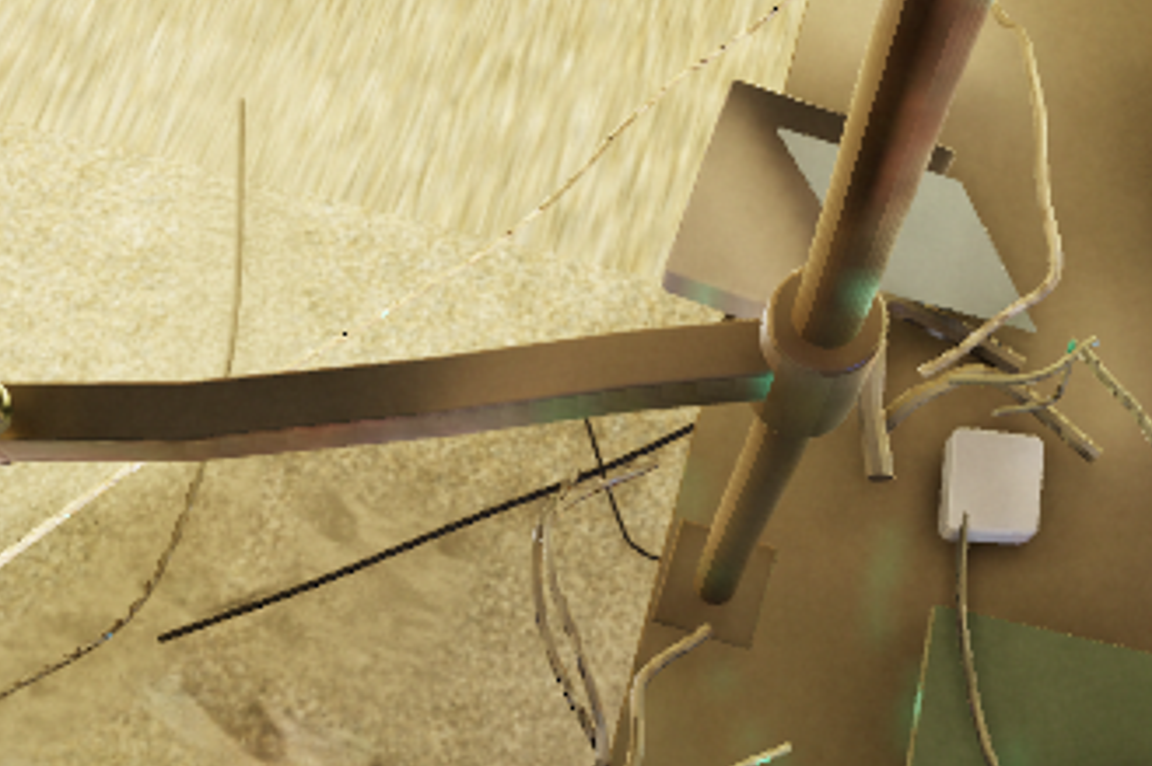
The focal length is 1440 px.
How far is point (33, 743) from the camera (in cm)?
146.1
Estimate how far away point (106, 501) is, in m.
1.55
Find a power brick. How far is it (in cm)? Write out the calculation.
Position in the image: (1010, 487)
Edge pixels: (986, 541), (995, 430)
Apparent span = sqrt((995 - 986)^2 + (541 - 430)^2) = 111 px
Physical span: about 6.0 cm
Depth = focal length * physical span / apparent span = 1440 * 6.0 / 111 = 77.8 cm
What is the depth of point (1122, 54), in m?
0.88
